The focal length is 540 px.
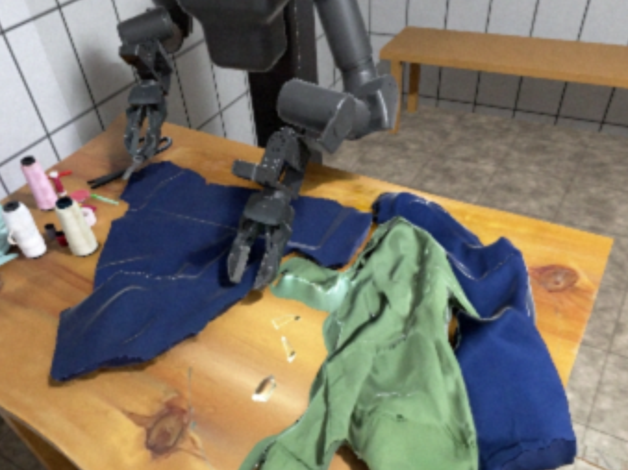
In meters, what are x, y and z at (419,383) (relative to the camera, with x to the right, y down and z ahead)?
(0.154, 0.225, 0.791)

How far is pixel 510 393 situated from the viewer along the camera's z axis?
771 mm

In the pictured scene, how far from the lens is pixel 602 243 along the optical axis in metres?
1.072

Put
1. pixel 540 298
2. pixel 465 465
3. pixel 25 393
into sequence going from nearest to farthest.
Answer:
pixel 465 465, pixel 25 393, pixel 540 298

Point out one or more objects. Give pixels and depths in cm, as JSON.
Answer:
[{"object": "green cloth", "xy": [410, 282], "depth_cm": 97.8}, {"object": "navy cloth", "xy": [508, 413], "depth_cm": 74.6}, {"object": "cream thread cone", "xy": [80, 245], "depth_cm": 112.2}, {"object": "white thread cone", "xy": [15, 211], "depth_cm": 107.5}]

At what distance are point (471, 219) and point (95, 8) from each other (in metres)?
1.451

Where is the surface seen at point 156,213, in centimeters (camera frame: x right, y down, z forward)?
(-36.8, -4.2, 124.5)

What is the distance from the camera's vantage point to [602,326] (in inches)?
78.09

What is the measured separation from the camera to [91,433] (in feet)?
2.586

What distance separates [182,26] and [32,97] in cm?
54.8

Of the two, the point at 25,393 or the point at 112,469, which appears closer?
the point at 112,469

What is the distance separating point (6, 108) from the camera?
1.649 metres

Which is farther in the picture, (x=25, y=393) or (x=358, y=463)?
(x=25, y=393)

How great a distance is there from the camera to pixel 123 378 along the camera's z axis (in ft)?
2.864

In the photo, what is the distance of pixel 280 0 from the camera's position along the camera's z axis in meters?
1.261

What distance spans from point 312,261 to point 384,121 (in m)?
0.319

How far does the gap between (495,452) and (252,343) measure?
0.423 m

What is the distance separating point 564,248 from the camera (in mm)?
1067
